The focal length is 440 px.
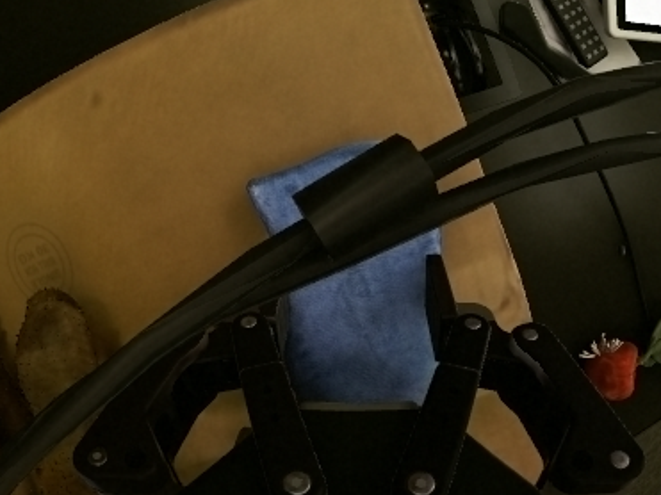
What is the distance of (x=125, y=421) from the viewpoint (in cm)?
9.7

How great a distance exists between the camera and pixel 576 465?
8.6 cm

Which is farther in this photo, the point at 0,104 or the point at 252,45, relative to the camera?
the point at 0,104

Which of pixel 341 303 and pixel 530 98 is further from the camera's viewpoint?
pixel 341 303

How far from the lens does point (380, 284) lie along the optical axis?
166 millimetres

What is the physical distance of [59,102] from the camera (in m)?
0.172

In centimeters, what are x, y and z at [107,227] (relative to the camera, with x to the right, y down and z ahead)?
(-10.3, -0.7, 18.4)

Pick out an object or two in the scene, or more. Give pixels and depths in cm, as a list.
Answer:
- remote (592, 50): 39.9 cm
- red turnip plushie (619, 365): 42.0 cm

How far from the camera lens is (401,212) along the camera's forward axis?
59 mm

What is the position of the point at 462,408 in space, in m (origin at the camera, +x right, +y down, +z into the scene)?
(0.030, 0.039, 0.095)

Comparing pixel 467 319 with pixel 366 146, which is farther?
pixel 366 146

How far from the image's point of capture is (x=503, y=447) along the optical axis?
209 millimetres

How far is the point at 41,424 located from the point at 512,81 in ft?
1.595

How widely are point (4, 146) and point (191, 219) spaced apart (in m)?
0.109

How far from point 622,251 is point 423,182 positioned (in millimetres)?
521

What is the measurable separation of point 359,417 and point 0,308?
211 millimetres

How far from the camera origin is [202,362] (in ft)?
0.407

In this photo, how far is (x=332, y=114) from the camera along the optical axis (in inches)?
6.89
